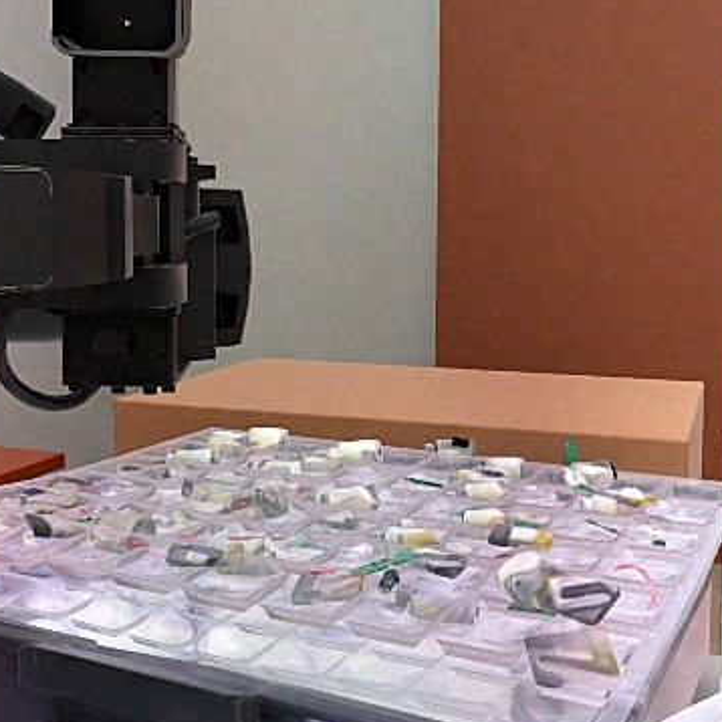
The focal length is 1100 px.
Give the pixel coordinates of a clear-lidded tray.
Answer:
(452,551)

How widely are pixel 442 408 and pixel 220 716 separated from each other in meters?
1.168

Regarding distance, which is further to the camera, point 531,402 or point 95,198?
point 531,402

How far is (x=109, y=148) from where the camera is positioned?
34.1 cm

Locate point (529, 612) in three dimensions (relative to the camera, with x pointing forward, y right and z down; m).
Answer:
(0.444, 0.066, 0.098)

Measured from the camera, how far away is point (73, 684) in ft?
1.350

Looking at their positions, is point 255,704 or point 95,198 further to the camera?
point 255,704

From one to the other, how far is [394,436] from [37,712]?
40.70 inches

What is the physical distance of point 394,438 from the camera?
1.454 m

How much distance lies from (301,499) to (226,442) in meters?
0.147

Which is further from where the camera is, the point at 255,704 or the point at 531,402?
the point at 531,402

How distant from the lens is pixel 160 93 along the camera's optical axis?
0.397 m

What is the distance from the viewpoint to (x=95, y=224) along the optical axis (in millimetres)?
247

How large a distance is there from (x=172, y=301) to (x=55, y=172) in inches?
4.91

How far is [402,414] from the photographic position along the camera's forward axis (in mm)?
1489

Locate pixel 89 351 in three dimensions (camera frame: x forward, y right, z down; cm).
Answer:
(40.3, -10.1, -0.3)

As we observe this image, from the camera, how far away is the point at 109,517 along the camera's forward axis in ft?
1.748

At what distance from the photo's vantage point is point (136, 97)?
1.303ft
